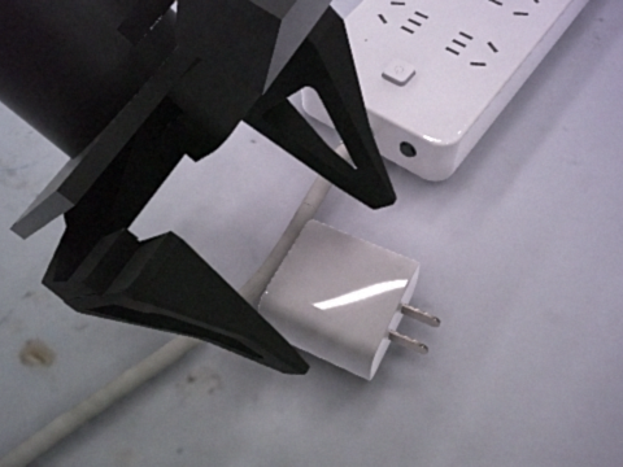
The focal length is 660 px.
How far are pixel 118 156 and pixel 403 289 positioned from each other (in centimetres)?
11.4

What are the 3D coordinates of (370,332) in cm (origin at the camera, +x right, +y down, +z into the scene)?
(2.2, 3.6, 24.2)

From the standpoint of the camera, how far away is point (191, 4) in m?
0.130

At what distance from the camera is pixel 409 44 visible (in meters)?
0.319

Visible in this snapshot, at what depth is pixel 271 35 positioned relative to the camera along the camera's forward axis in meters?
0.126

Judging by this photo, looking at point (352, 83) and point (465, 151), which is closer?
point (352, 83)

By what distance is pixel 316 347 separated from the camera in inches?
9.95

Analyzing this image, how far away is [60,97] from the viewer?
0.609 ft

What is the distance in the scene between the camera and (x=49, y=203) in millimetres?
175

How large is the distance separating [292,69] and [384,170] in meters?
0.053

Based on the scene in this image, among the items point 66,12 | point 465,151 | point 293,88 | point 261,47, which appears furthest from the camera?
point 465,151

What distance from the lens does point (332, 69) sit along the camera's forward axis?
0.737 ft

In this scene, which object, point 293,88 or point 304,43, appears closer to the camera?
point 304,43

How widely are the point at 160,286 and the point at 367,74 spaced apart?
0.571ft

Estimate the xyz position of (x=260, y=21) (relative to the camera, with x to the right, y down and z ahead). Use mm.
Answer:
(-10, -40, 124)

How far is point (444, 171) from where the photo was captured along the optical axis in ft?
0.997
